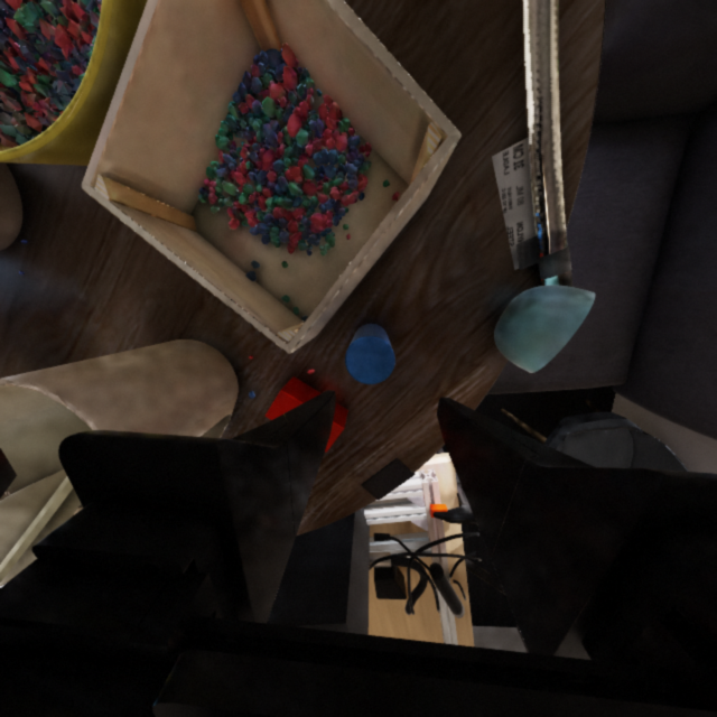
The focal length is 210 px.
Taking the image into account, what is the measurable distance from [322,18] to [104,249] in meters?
0.22

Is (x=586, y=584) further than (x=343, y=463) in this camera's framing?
No

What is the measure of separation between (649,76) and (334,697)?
105.8 centimetres

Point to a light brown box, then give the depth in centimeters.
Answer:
[229, 150], 14.6 centimeters

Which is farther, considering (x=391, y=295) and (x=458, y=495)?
(x=458, y=495)

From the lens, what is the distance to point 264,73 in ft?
0.43

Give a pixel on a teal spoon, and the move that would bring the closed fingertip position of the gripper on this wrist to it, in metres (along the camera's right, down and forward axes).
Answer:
(525, 318), offset (0.087, -0.047, 0.022)

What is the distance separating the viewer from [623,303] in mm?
743

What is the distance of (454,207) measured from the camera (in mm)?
152

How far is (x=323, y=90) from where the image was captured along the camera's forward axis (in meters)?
0.13

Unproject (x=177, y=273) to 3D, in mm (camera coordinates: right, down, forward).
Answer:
(-150, -70, 177)

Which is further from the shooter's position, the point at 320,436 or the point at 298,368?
the point at 298,368

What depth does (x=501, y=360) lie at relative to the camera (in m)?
0.18

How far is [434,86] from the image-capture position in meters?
0.14

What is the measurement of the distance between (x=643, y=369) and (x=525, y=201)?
1116 mm

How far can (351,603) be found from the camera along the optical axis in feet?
1.07

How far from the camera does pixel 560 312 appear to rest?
118 millimetres

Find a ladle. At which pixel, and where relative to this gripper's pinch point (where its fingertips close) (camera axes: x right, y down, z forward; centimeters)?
(543, 219), offset (10.8, -11.4, 3.3)

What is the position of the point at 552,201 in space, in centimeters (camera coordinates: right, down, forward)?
(12.3, -9.9, 13.5)

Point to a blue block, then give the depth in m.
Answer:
(365, 346), 0.122 m

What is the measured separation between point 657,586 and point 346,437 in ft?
0.63
